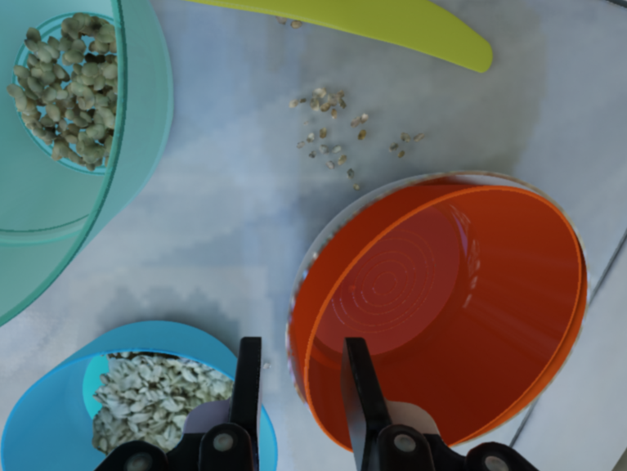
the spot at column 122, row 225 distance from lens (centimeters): 19.0
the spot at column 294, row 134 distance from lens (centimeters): 19.6
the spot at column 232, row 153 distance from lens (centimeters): 19.2
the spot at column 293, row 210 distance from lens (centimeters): 20.5
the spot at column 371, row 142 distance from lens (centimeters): 20.5
